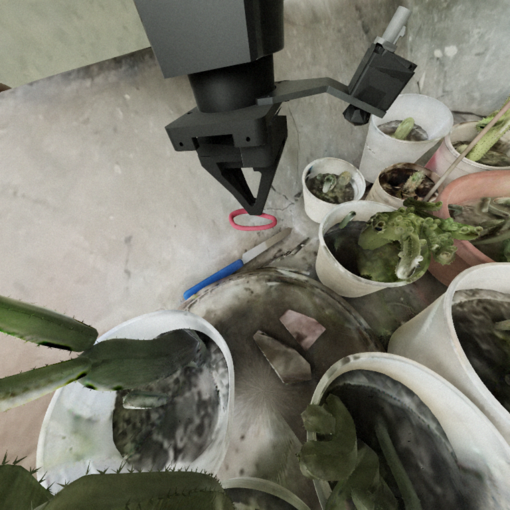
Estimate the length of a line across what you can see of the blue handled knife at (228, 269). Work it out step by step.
Physical size ~ 20.0 cm
Opposite edges: (184, 298), (291, 229)
Size in the image = sqrt((291 - 184)**2 + (298 - 229)**2) = 127 px
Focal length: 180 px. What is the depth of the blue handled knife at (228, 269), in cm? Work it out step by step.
Distance = focal length * physical size / size in the image = 180 * 20.0 / 127 = 28.3 cm
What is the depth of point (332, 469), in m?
0.08
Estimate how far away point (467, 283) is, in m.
0.16
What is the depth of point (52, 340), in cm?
7.8
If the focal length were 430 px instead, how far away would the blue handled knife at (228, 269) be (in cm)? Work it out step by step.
Distance = focal length * physical size / size in the image = 430 * 20.0 / 127 = 67.7 cm
